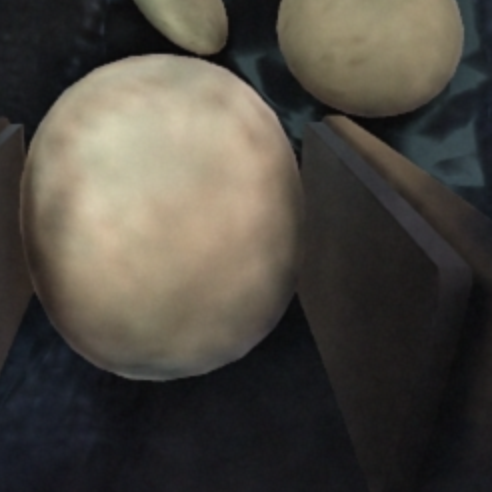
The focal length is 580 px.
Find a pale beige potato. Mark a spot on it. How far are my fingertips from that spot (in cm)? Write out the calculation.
Where the fingertips would meet: at (165, 205), depth ≈ 9.4 cm
Pale beige potato: at (153, 191), depth ≈ 7.5 cm
Forward = object depth − fingertip depth = 7.5 − 9.4 = -1.9 cm
Right of the fingertips ≈ -0.1 cm
Down from the fingertips ≈ -0.2 cm
Distance = √(forward² + right² + down²) = √((-1.9)² + (-0.1)² + (-0.2)²) = 1.9 cm
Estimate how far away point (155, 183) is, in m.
0.07
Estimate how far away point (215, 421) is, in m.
0.10
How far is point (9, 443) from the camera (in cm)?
10.8
